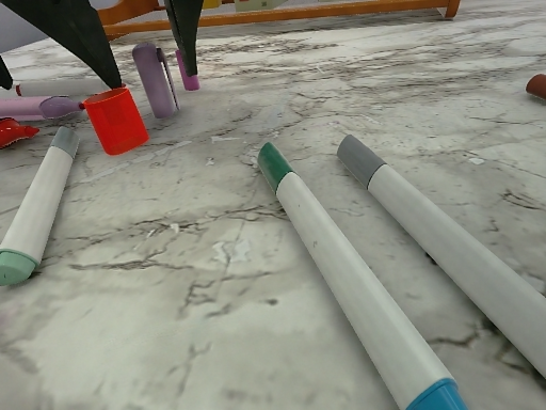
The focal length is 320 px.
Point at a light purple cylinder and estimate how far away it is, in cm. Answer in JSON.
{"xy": [160, 109], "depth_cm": 22.1}
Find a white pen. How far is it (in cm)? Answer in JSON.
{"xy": [490, 292], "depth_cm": 8.3}
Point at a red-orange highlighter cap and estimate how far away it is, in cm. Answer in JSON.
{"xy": [122, 133], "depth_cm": 18.4}
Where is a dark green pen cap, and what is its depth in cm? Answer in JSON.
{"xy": [274, 168], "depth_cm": 13.8}
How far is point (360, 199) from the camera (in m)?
0.13
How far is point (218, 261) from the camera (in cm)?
11.3
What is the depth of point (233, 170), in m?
0.16
